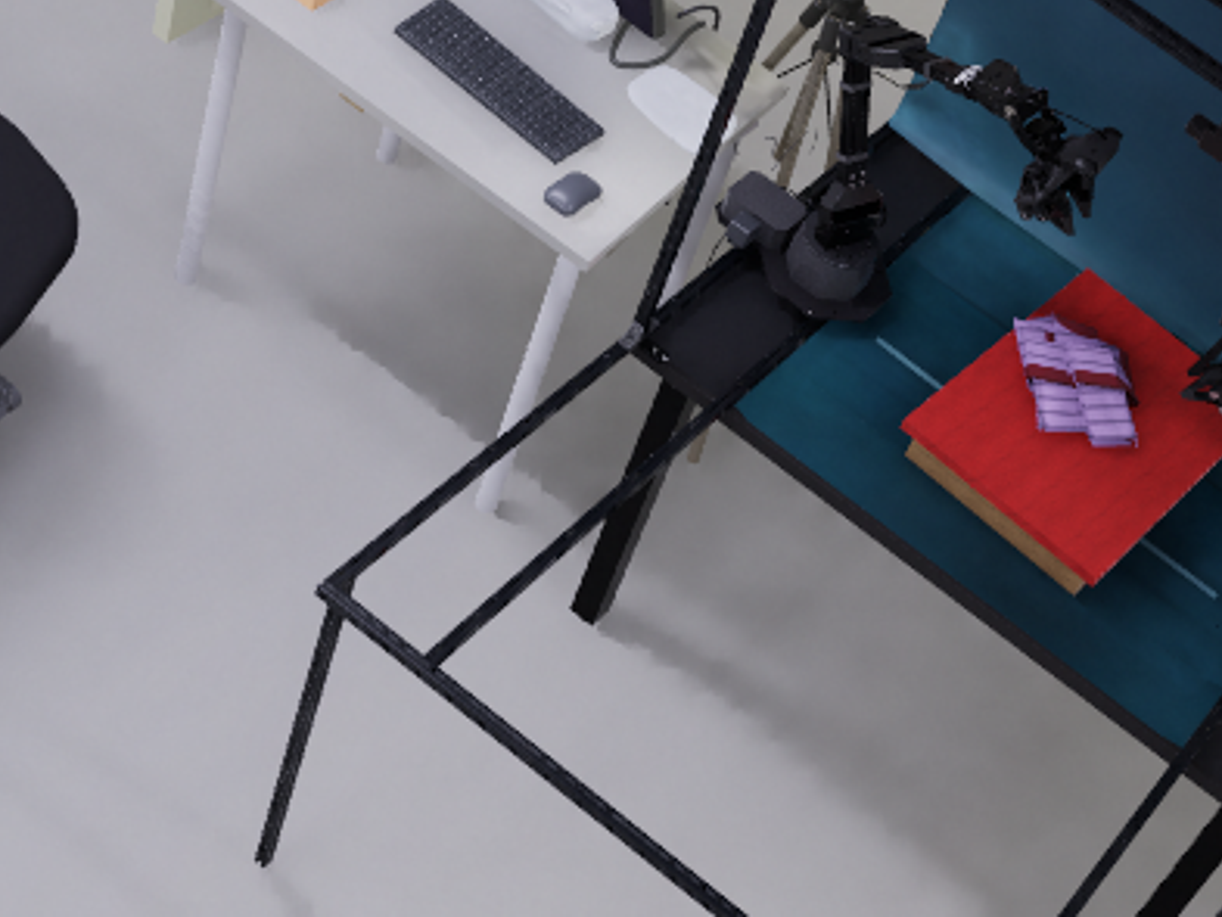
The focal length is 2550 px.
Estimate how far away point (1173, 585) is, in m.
3.823
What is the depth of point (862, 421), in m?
3.827
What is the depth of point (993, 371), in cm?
387.5
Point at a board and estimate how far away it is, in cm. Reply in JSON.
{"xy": [968, 424], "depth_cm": 378.3}
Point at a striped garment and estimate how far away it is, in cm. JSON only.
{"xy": [1080, 377], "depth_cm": 387.2}
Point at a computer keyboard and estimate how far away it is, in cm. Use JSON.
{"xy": [430, 35], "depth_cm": 405.8}
